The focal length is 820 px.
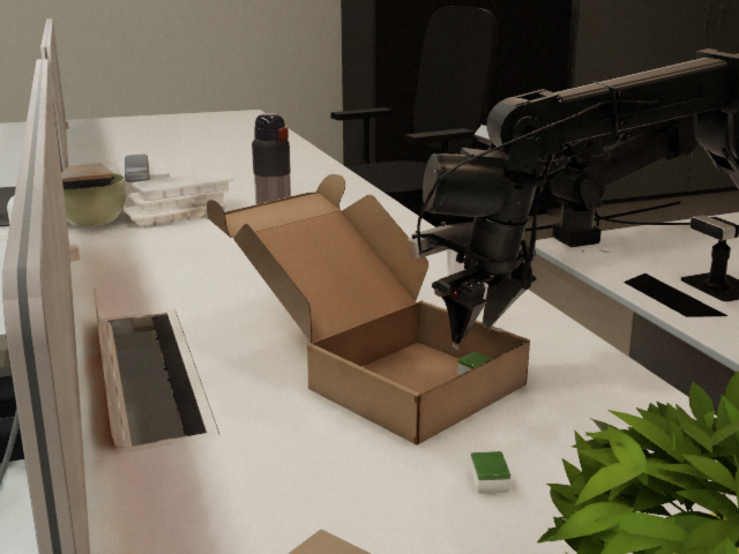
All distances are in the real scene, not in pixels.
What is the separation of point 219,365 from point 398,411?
0.967ft

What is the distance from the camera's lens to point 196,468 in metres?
0.857

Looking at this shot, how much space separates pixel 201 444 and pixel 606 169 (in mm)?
967

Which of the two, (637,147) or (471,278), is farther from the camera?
(637,147)

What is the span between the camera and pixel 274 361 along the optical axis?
109.0 centimetres

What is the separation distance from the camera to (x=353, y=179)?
2.054 m

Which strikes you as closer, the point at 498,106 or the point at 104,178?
the point at 498,106

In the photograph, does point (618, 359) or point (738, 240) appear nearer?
point (618, 359)

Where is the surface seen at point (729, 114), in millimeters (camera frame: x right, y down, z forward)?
(380, -171, 856)

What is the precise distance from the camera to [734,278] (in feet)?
4.455

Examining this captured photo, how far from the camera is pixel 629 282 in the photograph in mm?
1364

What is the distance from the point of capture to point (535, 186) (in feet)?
2.849

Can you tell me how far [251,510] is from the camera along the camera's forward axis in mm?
788

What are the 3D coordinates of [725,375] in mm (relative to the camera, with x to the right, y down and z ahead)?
(583, 162, 1327)

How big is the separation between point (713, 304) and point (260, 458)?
77.9 cm

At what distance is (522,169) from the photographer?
0.842 m

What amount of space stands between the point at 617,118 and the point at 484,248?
19.5 centimetres

